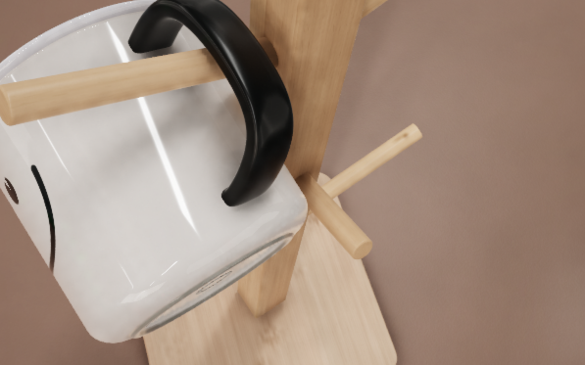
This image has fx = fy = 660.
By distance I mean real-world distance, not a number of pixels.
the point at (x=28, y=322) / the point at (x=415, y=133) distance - 29.7 cm
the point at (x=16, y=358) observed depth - 45.5 cm
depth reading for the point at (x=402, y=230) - 52.1 cm
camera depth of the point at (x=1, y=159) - 21.5 cm
